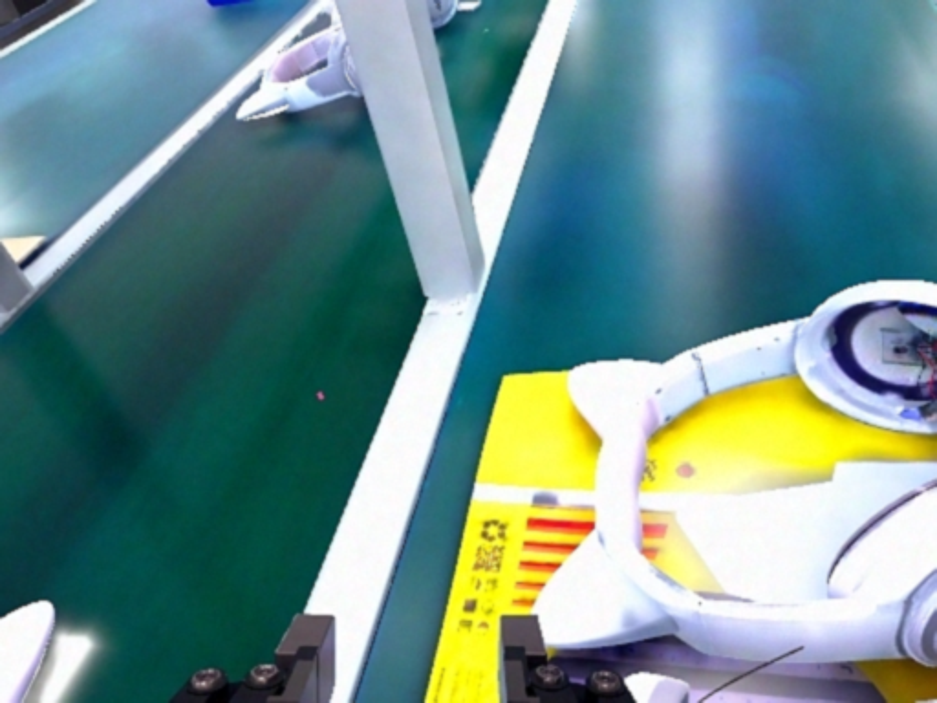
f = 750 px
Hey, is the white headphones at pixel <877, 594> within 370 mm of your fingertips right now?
yep
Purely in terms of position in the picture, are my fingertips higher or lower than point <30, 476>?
In the picture, the fingertips appear lower than point <30, 476>.
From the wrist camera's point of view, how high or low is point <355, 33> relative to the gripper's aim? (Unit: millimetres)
Point <355, 33> is 220 mm up.
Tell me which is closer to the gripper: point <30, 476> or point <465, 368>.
Nearer: point <465, 368>
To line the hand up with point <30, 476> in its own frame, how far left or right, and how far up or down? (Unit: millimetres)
It's 285 mm left and 58 mm down in the gripper's frame.
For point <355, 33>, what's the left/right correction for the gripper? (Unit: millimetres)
Around 55 mm left.
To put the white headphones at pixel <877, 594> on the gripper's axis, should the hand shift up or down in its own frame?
Shift down.
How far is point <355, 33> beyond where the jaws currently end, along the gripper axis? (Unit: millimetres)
About 307 mm, forward only.
